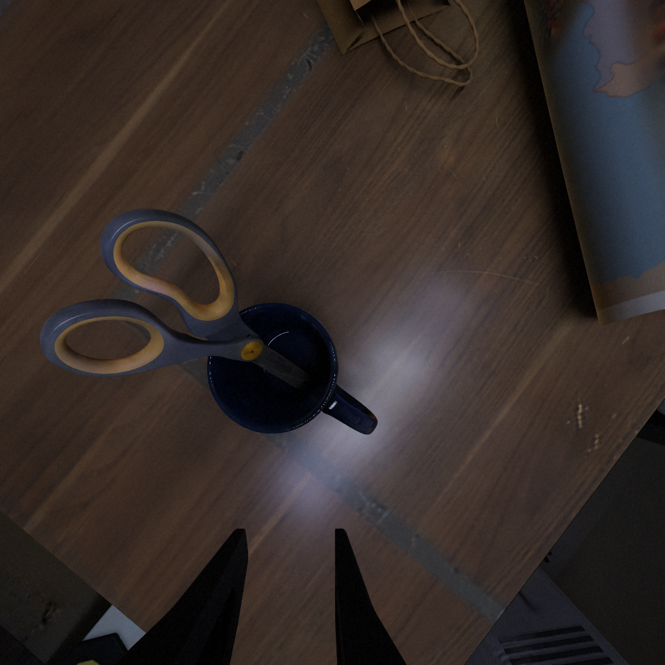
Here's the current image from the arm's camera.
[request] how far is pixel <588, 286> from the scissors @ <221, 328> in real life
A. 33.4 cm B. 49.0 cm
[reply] A
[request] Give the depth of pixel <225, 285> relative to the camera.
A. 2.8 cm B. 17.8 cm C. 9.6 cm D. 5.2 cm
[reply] B
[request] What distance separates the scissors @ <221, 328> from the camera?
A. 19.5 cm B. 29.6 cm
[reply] A
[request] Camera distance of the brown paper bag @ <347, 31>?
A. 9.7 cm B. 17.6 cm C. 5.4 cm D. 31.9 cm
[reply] D
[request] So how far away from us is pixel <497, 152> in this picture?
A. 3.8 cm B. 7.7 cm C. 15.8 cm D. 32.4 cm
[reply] D
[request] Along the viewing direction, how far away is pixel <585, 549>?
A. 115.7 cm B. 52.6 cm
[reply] A
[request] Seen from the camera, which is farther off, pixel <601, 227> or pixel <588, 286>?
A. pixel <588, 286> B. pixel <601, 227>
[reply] A
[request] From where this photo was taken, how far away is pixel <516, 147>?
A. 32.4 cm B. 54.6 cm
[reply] A
